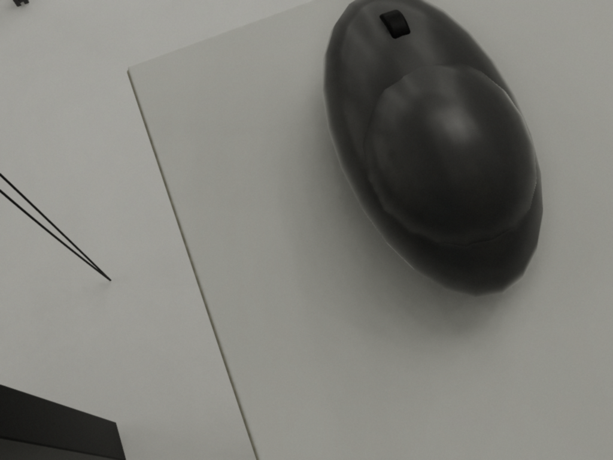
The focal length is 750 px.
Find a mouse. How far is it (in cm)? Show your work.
Position in the image: (452, 179)
Edges: (350, 186), (517, 102)
Apparent size = sqrt((517 - 350)**2 + (186 - 102)**2) = 187 px
Real size ~ 5.6 cm
Distance = focal length * real size / apparent size = 750 * 5.6 / 187 = 22.5 cm
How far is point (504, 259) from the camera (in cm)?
21.7
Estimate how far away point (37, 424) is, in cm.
68.6
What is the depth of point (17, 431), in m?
0.637
